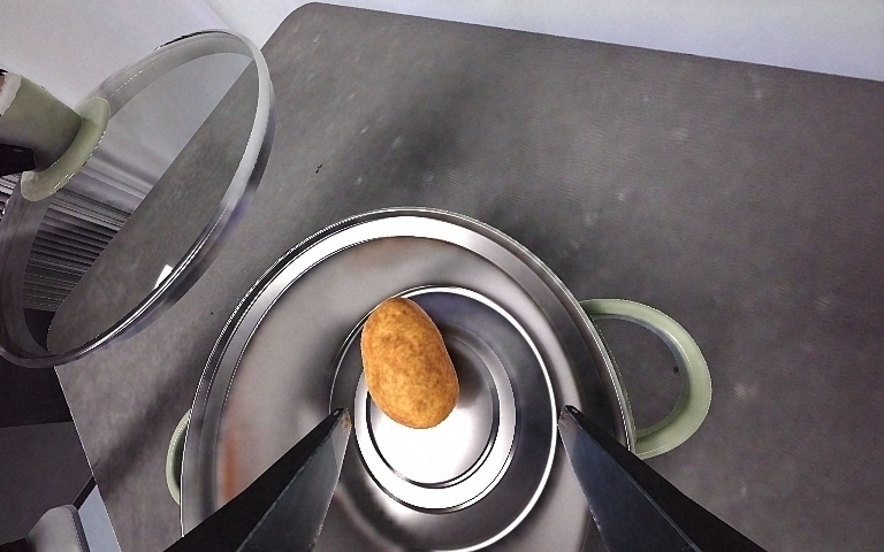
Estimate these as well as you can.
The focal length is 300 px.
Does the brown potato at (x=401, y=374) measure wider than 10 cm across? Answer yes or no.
No

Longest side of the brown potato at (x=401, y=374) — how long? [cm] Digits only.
8.8

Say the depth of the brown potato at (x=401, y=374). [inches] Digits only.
7.5

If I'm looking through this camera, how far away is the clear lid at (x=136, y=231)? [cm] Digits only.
14.4

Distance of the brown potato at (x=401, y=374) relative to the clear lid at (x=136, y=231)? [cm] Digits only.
15.2

